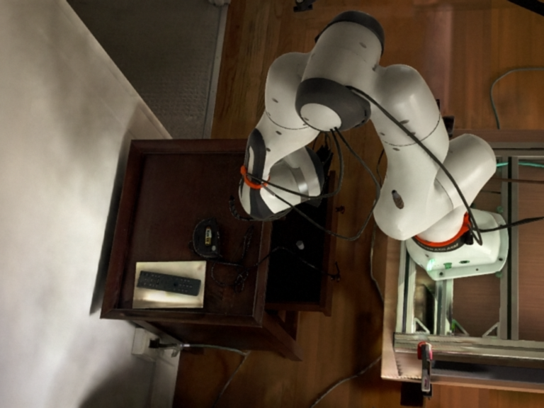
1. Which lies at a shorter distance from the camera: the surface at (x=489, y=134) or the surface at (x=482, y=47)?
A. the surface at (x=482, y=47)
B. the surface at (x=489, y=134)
B
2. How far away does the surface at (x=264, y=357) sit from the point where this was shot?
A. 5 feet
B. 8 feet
B
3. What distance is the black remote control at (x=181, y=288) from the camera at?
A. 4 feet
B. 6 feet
B
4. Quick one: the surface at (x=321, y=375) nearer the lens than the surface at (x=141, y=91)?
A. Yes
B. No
A
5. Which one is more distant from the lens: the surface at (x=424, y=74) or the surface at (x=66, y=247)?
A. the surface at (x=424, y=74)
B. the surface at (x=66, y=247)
A
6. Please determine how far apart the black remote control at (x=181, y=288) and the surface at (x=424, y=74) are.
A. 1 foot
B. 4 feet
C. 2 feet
B
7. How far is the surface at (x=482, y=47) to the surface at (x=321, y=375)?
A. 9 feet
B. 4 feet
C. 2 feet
B
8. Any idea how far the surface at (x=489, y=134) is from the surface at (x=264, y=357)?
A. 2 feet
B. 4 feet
B
